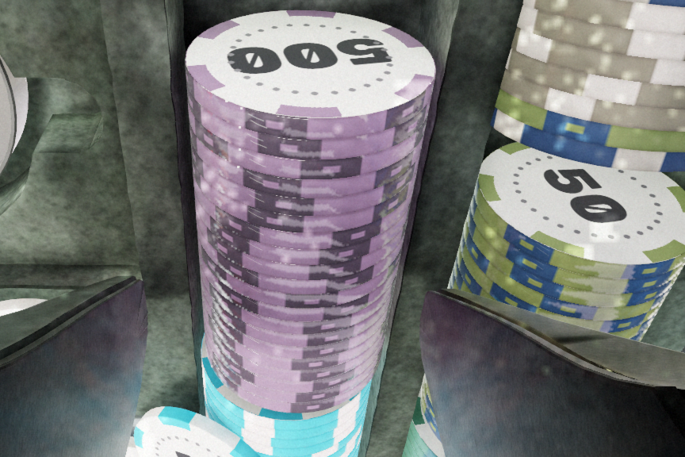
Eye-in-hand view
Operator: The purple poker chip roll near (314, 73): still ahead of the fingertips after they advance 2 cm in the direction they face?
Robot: Nope
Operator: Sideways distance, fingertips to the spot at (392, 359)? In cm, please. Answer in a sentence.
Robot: To be in line with the spot at (392, 359), the fingertips should slide 2 cm to the right.
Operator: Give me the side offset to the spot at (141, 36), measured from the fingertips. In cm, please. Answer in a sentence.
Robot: Measured left/right from the fingertips, the spot at (141, 36) sits 2 cm to the left.
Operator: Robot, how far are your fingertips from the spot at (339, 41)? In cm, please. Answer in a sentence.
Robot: Measured at the fingertips, my distance to the spot at (339, 41) is 4 cm.
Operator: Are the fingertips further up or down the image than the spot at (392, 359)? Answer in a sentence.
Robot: In the image, the fingertips appear further up.
